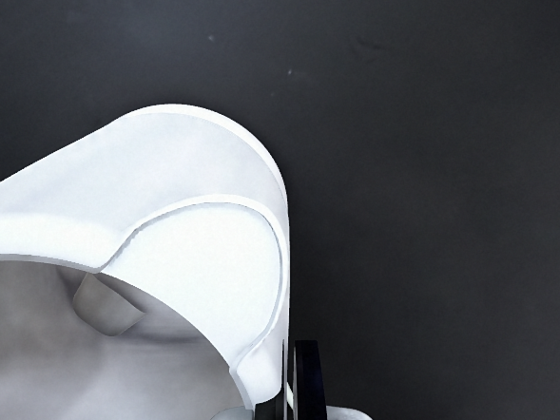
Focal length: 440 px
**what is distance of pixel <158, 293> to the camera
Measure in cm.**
Roughly 10.1 cm.

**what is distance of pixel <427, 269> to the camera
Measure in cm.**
Roughly 30.2 cm.

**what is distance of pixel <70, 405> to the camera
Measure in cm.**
Roughly 19.8 cm.

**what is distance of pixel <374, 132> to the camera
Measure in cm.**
Roughly 27.2 cm.

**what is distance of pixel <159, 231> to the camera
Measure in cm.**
Roughly 10.0 cm.

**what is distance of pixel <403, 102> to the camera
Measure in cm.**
Roughly 26.6 cm.

